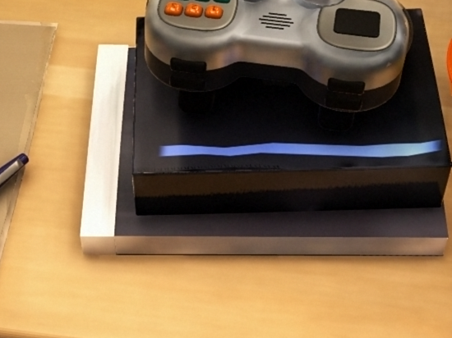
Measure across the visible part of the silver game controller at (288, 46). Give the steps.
Real span ~ 13.7 cm
Edges: (144, 29), (404, 60)
Span in the image = sqrt((404 - 144)**2 + (60 - 29)**2) = 262 px
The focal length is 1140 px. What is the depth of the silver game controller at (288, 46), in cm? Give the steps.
Distance from the camera = focal length * real span / span in the image = 1140 * 13.7 / 262 = 59.6 cm
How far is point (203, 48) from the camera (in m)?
0.591
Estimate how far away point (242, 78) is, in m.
0.656
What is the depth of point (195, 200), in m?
0.636
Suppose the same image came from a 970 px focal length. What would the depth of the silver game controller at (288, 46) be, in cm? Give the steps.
Distance from the camera = focal length * real span / span in the image = 970 * 13.7 / 262 = 50.7 cm
